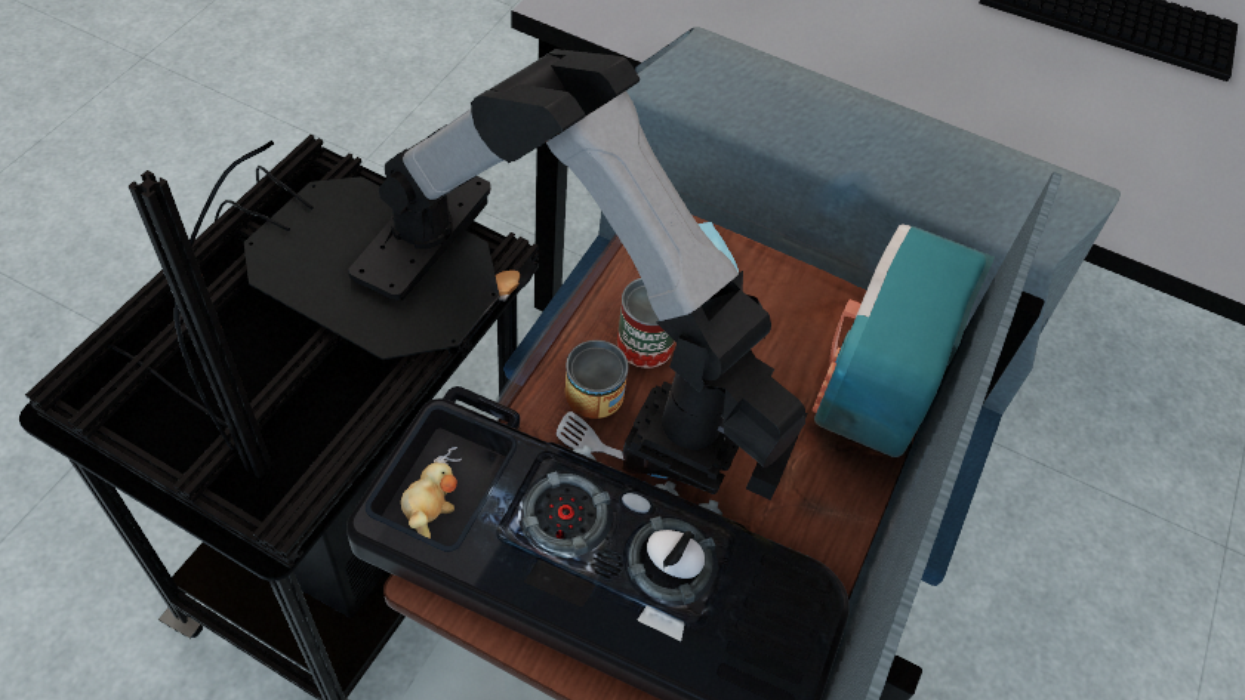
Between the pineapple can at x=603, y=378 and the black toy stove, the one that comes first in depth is the black toy stove.
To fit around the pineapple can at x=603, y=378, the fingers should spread 6.3 cm.
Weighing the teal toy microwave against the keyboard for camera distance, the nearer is the teal toy microwave.
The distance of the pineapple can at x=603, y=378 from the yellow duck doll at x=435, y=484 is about 20.6 cm.
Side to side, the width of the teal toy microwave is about 12.0 cm.
